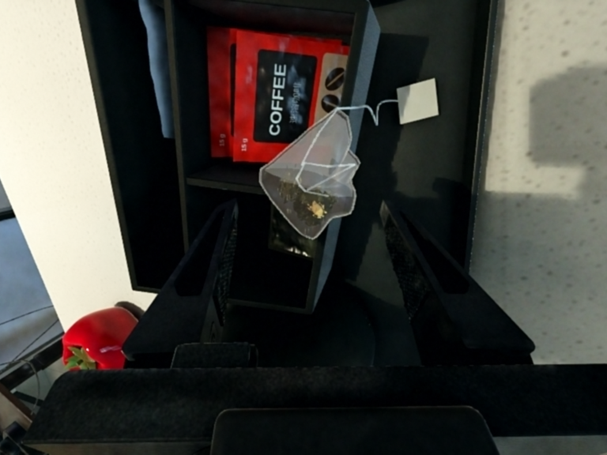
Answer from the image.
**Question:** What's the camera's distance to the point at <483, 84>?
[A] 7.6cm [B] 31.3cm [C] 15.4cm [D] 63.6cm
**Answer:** C

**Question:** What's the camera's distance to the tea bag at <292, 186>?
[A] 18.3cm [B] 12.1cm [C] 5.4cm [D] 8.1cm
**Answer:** B

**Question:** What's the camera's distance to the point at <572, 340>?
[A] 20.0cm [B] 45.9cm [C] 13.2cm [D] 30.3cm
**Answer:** A

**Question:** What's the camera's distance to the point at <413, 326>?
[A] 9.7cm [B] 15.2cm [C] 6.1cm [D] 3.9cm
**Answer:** A

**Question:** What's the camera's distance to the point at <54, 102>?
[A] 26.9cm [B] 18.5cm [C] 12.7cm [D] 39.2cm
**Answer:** A

